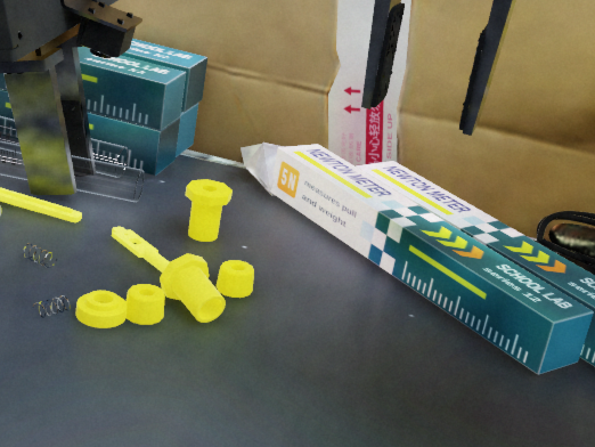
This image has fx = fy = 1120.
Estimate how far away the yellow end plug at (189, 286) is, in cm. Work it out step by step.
True size ~ 3.4 cm
Endpoints: (176, 258), (206, 322)
Size in the image = sqrt((206 - 176)**2 + (322 - 258)**2) = 71 px
Depth = focal length * true size / size in the image = 1120 * 3.4 / 71 = 53.6 cm
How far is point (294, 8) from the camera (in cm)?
69.7
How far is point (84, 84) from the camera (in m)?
0.66
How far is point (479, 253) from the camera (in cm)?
58.6
